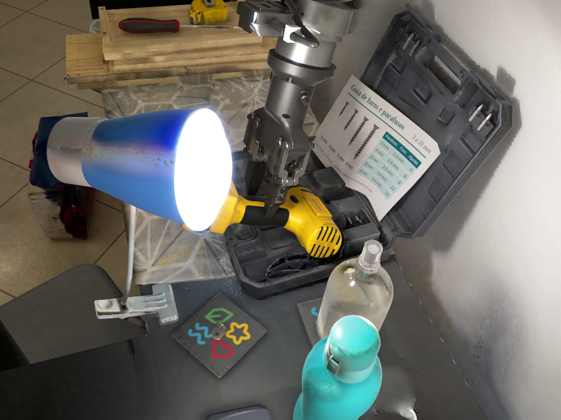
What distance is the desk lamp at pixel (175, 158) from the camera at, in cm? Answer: about 36.2 cm
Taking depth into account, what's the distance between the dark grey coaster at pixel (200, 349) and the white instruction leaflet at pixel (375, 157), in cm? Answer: about 37.3 cm
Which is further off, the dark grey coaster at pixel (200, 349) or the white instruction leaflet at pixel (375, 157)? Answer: the white instruction leaflet
